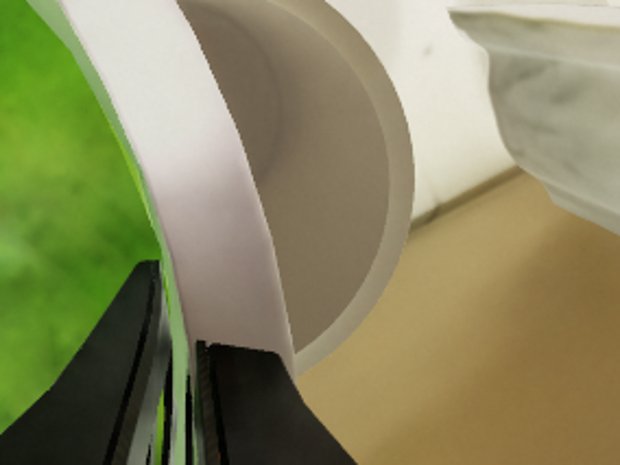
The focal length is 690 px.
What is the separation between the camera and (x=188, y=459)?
87mm

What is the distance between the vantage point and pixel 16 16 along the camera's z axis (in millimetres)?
95

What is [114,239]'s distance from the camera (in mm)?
99

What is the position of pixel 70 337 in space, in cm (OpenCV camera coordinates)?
(-3.6, 1.6, 10.1)

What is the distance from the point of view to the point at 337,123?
29.46 inches

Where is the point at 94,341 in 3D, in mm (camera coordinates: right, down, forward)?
(-23, 12, 72)

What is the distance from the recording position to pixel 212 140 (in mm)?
72

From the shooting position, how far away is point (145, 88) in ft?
0.235

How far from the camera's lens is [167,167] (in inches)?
2.86

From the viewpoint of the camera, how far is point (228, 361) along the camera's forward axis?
72mm

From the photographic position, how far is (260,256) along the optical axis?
0.241ft
